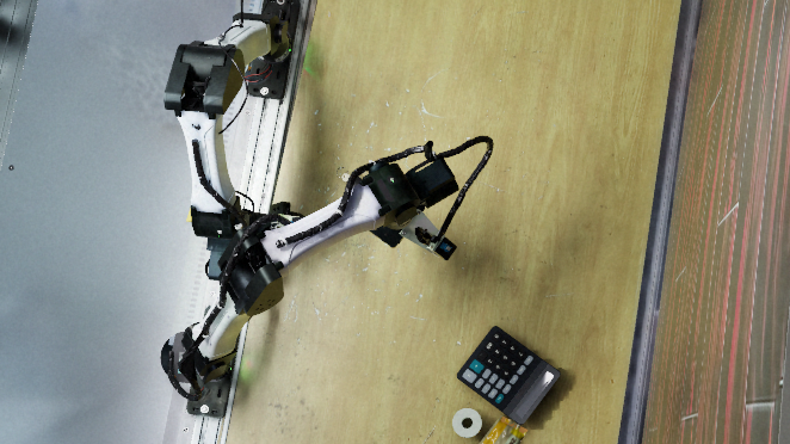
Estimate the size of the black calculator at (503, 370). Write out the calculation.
Real span ~ 15.1 cm
Edges: (475, 349), (541, 399)
Span in pixels = sqrt((541 - 475)**2 + (399 - 349)**2) = 83 px
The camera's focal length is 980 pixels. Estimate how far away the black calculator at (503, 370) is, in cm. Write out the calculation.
Distance = focal length * real span / span in pixels = 980 * 15.1 / 83 = 178.3 cm
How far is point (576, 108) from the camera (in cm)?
182.6
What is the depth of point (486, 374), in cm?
175.6
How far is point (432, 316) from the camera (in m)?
1.790
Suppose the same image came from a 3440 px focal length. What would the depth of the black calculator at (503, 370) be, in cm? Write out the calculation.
Distance = focal length * real span / span in pixels = 3440 * 15.1 / 83 = 625.8 cm
